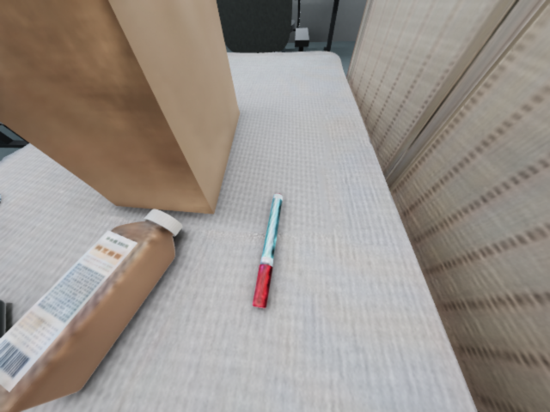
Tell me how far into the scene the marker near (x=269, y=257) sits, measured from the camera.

19.3 centimeters

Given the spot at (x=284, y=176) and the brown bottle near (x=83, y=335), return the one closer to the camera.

the brown bottle near (x=83, y=335)

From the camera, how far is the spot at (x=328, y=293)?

18.4 centimeters

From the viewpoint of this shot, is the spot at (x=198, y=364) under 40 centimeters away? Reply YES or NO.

YES

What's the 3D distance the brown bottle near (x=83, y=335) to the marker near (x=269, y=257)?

16.3 centimeters

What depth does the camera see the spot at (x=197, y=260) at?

20.8 centimeters

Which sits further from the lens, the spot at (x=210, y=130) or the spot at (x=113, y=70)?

the spot at (x=210, y=130)

